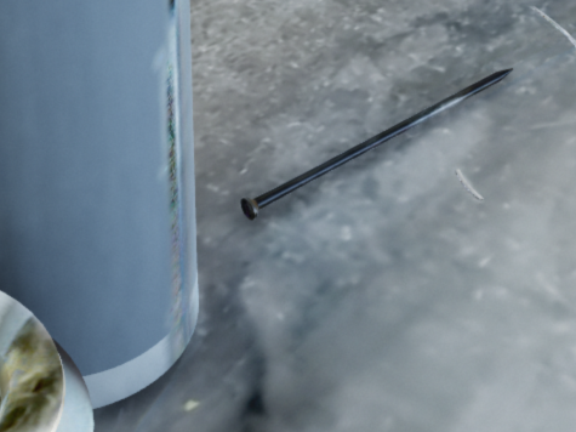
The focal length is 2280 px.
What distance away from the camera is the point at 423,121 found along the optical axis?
869 mm

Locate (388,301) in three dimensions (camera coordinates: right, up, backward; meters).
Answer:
(0.036, -0.030, -0.807)

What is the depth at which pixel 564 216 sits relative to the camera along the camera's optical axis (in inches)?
32.98

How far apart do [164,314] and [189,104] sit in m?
0.078

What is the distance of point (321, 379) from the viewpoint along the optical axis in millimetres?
782

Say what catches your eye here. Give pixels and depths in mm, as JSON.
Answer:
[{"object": "dark steel nail", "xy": [336, 162], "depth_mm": 848}]

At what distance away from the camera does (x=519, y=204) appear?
842 millimetres

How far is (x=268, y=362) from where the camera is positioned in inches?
30.98

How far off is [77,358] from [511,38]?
0.255 m

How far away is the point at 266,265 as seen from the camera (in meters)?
0.819

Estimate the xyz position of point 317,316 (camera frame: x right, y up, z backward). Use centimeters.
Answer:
(1.0, -3.5, -80.2)

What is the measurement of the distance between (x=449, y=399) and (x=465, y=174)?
0.110m

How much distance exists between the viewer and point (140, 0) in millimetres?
656

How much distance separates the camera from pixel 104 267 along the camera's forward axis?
28.36 inches
